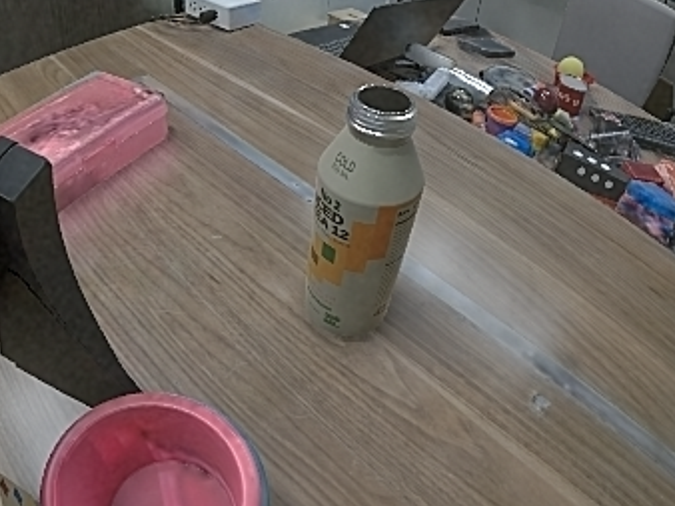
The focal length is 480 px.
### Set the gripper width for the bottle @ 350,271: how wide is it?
Around 6.1 cm.

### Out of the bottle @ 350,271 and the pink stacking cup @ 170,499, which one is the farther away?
The bottle.

